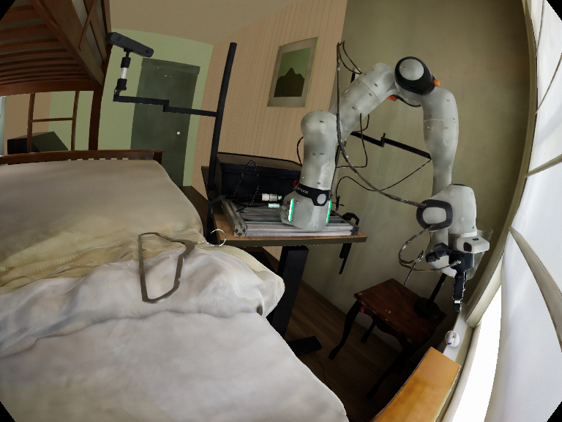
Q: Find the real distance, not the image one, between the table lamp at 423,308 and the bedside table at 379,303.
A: 23.2 centimetres
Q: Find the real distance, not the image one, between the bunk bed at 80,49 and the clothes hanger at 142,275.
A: 84.8 centimetres
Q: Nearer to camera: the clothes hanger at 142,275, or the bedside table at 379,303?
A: the clothes hanger
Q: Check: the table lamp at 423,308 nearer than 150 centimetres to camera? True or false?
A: true
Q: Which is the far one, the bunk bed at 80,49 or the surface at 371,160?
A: the surface at 371,160
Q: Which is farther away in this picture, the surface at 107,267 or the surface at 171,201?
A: the surface at 171,201
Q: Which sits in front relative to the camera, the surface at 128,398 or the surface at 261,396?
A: the surface at 128,398
